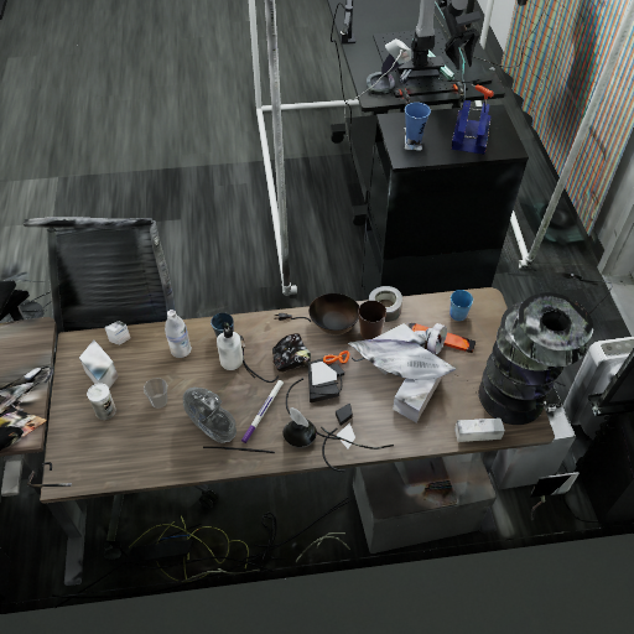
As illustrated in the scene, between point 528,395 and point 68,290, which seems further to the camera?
point 68,290

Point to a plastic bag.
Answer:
(409, 362)

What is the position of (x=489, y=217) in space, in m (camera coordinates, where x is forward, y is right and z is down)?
(2.880, 0.676, -0.390)

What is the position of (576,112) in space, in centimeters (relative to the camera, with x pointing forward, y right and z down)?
(361.0, 127.2, -100.5)

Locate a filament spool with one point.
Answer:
[568, 346]

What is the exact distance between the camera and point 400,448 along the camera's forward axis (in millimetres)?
2200

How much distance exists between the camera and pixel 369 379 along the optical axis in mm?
2353

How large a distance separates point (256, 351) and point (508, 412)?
0.823 m

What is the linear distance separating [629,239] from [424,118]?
1384mm

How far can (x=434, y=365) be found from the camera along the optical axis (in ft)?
7.492

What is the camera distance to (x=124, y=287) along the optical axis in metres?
2.457

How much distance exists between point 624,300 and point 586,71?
43.15 inches

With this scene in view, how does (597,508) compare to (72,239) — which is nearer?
(72,239)

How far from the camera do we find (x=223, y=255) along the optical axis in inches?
144.45

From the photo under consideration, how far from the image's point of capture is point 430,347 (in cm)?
235.2

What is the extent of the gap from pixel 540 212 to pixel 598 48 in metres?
0.861

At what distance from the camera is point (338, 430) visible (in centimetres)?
223.8

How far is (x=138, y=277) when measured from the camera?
2.435 meters

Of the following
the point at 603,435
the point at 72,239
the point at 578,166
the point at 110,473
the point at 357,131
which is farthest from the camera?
the point at 357,131
